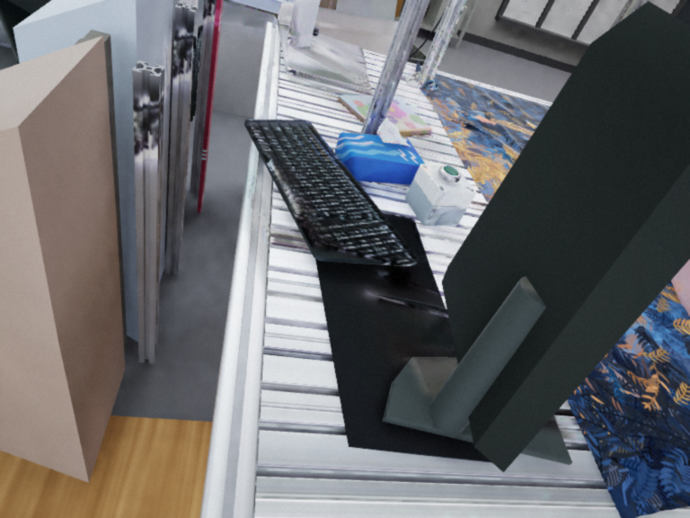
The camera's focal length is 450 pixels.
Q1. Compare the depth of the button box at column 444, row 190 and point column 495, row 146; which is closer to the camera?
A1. button box at column 444, row 190

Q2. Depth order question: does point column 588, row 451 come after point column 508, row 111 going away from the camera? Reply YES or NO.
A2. NO.

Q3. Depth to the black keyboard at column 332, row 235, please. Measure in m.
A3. 0.593

